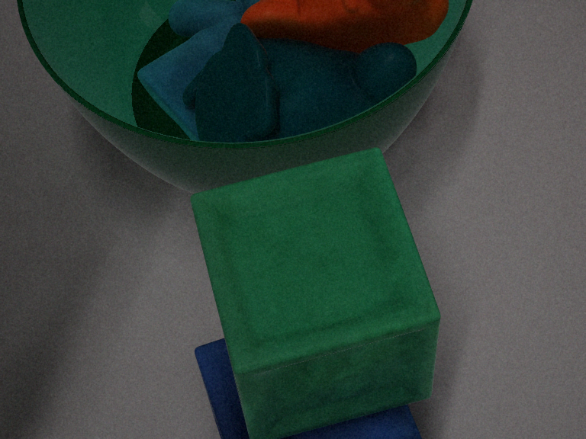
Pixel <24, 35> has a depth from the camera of 50 centimetres.
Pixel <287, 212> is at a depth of 33 centimetres.
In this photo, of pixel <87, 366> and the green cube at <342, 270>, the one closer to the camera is the green cube at <342, 270>.
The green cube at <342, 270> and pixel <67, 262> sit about 16 centimetres from each other.
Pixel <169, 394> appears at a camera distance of 41 centimetres.
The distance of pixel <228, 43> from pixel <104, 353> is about 11 centimetres.
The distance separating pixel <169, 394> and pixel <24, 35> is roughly 17 centimetres.
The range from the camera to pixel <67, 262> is 44 centimetres.
